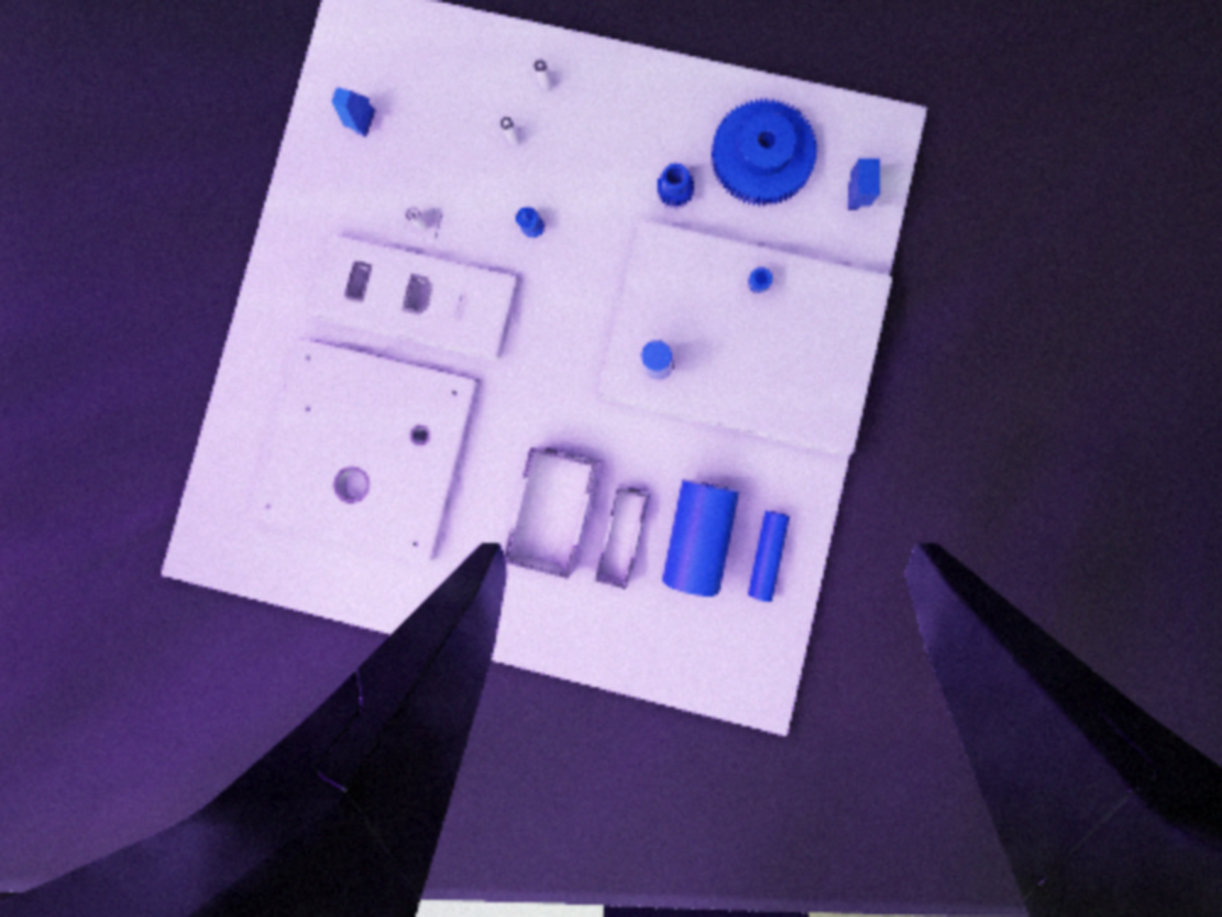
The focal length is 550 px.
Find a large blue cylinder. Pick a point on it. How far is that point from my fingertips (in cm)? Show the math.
Where the fingertips would meet: at (708, 563), depth ~ 11.8 cm
Large blue cylinder: at (707, 544), depth ~ 29.3 cm
Forward = object depth - fingertip depth = 29.3 - 11.8 = 17.5 cm
Right of the fingertips ~ 1.4 cm
Down from the fingertips ~ 3.9 cm
Total distance = sqrt(forward**2 + right**2 + down**2) = sqrt(17.5**2 + 1.4**2 + 3.9**2) = 18.0 cm
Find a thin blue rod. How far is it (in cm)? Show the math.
Pixel: (768, 558)
Edges: (759, 601), (777, 511)
Size in the image = sqrt((777 - 759)**2 + (601 - 511)**2) = 92 px
Actual size ~ 5.1 cm
Depth = focal length * actual size / size in the image = 550 * 5.1 / 92 = 30.5 cm
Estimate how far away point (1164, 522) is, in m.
0.326
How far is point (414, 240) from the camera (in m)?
0.339
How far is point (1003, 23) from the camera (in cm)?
34.5
